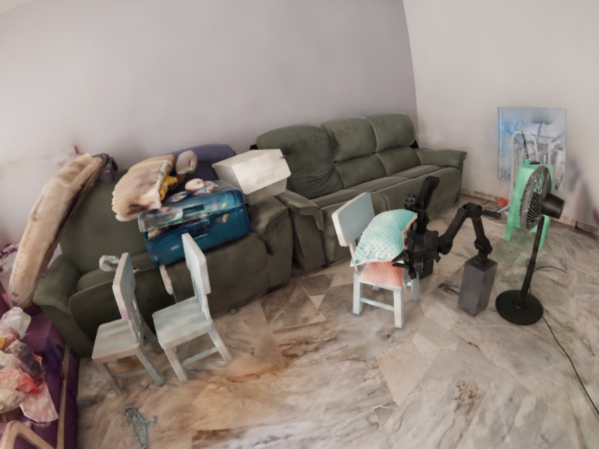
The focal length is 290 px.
- estimated depth of the storage bin at 265,166: 6.2 ft
- the spot at pixel 213,70 depth beyond the turquoise pillow at 388,235: 3.0 ft
- deeper object, the chair at 115,347 vs the spot at pixel 217,246: the spot at pixel 217,246
